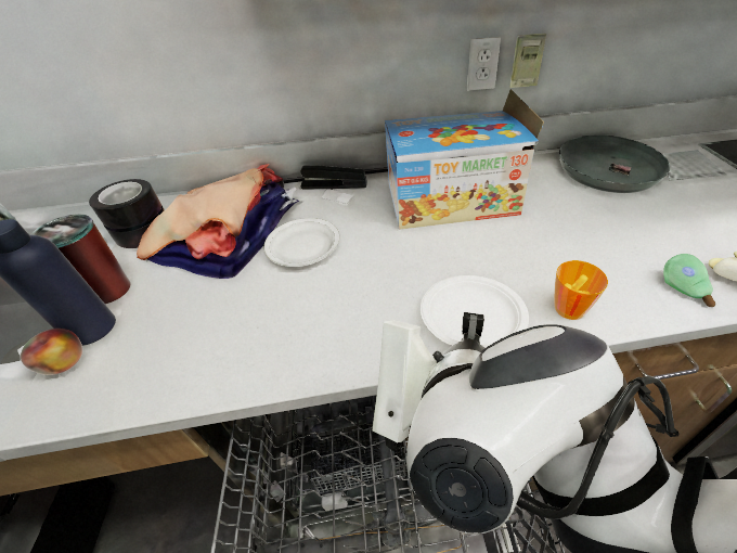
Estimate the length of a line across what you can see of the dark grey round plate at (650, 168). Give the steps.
True size ≈ 26.1 cm
Edge pixels: (561, 164), (669, 164)
Size in pixels = 669 − 561 = 108 px
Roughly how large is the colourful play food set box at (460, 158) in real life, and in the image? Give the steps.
True size ≈ 29.8 cm
Edge pixels: (388, 167), (534, 150)
Size in pixels = √((534 − 388)² + (167 − 150)²) = 147 px
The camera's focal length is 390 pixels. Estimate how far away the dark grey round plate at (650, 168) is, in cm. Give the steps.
Depth = focal length × true size / size in pixels = 390 × 26.1 / 108 = 94.2 cm
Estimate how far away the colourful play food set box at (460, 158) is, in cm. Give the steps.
Depth = focal length × true size / size in pixels = 390 × 29.8 / 147 = 79.1 cm
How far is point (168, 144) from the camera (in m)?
0.918
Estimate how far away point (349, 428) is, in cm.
126.6
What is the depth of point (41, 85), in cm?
79.6
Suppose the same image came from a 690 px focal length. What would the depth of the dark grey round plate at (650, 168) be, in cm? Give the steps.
Depth = focal length × true size / size in pixels = 690 × 26.1 / 108 = 166.8 cm
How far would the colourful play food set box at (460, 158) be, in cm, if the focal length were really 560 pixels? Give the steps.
Depth = focal length × true size / size in pixels = 560 × 29.8 / 147 = 113.5 cm
